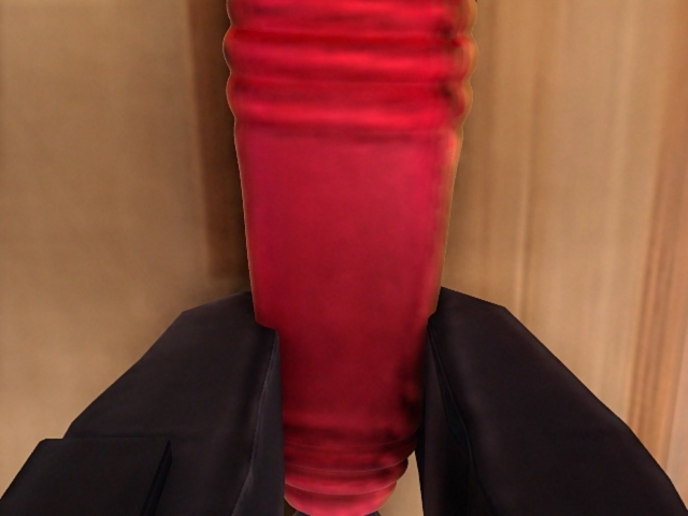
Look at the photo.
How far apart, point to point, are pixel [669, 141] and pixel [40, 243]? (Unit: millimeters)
87 millimeters
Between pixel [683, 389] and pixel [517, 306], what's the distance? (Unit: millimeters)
29 millimeters
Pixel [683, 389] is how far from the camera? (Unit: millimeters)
114 millimeters
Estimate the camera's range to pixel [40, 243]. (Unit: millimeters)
106 millimeters
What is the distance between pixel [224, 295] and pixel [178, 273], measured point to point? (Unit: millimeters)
7 millimeters
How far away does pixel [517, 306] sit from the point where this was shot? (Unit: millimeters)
109 millimeters
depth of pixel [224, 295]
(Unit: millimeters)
108 millimeters
